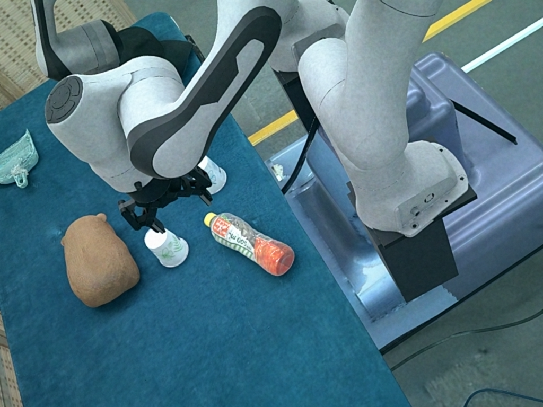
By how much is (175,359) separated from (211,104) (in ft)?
2.308

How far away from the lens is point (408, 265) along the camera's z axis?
1414 millimetres

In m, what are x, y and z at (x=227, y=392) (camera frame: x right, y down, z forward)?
(-0.084, 0.361, 1.257)

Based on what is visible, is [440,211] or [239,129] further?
[239,129]

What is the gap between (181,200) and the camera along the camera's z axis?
151.8cm

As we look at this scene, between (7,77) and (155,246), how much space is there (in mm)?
1007

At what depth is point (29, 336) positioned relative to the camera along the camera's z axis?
1.485 meters

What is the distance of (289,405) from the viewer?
120.3cm

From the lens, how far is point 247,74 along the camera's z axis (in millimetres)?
788

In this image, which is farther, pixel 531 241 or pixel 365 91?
pixel 531 241

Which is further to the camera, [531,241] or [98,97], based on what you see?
[531,241]

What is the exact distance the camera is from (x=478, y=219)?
160.3 centimetres

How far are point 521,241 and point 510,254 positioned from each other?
4.9 cm

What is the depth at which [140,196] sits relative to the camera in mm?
978

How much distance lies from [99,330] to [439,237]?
29.62 inches

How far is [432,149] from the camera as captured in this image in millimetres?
1262

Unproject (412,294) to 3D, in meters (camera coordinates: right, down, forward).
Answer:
(0.330, 0.214, 1.540)
